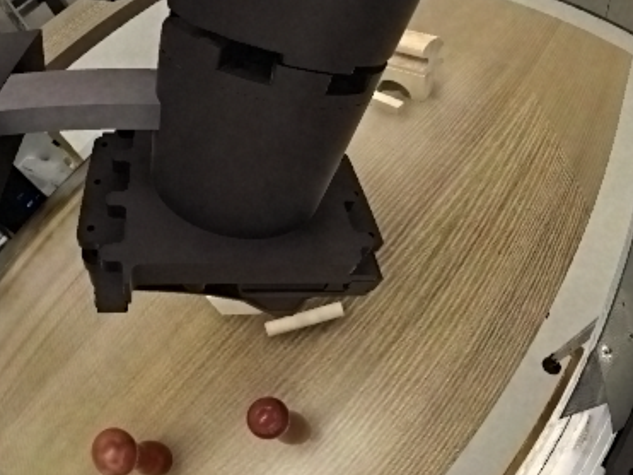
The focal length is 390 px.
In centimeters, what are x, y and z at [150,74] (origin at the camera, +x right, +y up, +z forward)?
(-4.4, 4.7, 9.7)

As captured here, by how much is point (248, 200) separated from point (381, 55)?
1.89 inches

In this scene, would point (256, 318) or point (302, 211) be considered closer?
point (302, 211)

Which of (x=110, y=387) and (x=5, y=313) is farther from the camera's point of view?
(x=5, y=313)

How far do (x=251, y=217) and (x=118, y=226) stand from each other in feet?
0.132

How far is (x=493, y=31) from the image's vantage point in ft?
1.317

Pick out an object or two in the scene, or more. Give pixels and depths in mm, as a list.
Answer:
- dark red wooden peg (265, 421): 140 mm
- wooden dowel (280, 323): 230 mm
- wooden arch (420, 89): 326 mm

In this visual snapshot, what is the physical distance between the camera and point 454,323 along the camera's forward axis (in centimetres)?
22.4

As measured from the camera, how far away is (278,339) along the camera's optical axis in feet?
0.769

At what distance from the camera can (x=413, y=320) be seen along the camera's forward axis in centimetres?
22.9

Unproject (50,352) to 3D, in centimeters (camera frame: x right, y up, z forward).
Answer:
(-21.3, -8.6, 25.2)

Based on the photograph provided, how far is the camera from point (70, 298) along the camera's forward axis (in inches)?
10.96

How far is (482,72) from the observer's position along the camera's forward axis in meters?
0.355

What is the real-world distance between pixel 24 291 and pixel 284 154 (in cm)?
34.0

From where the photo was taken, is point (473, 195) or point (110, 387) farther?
point (473, 195)

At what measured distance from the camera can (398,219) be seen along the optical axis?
0.271 metres

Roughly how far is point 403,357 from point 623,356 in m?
0.148

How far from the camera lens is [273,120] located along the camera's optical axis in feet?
0.265
